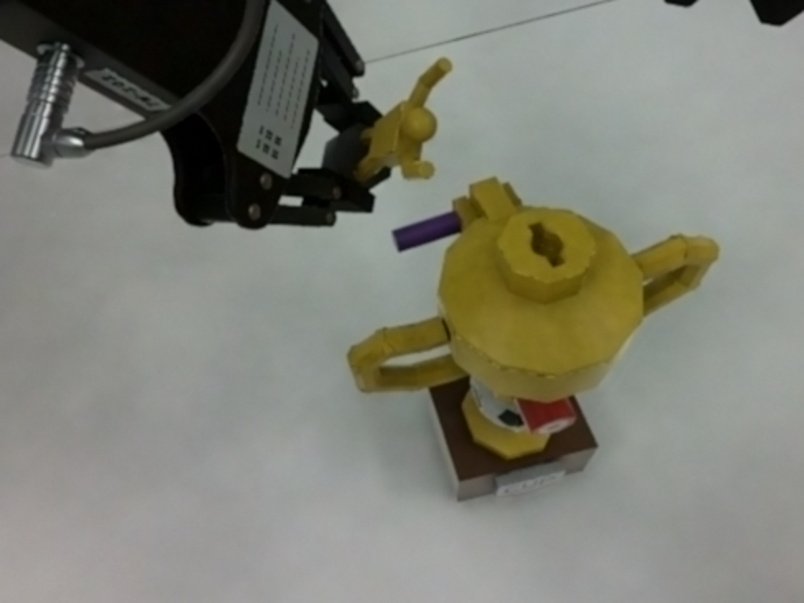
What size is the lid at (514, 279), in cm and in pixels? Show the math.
Actual size ≈ 7.3 cm
Edge pixels: (446, 248), (632, 333)
Apparent size = √((632 − 446)² + (333 − 248)²) = 205 px
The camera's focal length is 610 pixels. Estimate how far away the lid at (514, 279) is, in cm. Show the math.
Depth = focal length × actual size / apparent size = 610 × 7.3 / 205 = 21.7 cm
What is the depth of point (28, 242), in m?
0.56
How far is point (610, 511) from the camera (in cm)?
35.7
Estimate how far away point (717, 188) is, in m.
0.46
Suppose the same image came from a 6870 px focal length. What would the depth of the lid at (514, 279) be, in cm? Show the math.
Depth = focal length × actual size / apparent size = 6870 × 7.3 / 205 = 244.6 cm
